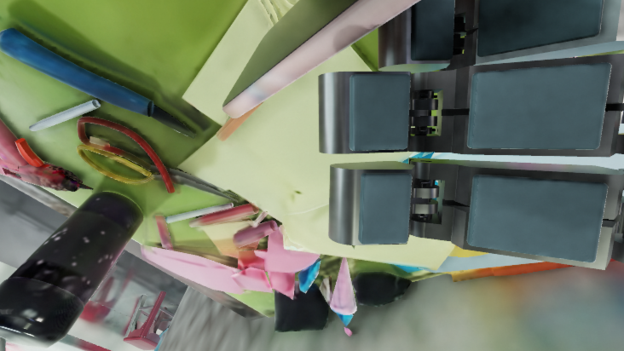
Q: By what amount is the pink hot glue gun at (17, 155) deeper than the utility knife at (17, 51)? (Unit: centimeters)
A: 8.3
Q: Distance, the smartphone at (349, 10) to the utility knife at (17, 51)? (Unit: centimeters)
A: 33.7
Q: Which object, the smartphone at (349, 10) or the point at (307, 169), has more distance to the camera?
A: point at (307, 169)
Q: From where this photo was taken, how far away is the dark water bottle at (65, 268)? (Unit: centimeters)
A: 29.6
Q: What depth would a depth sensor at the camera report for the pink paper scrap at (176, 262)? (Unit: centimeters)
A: 47.9
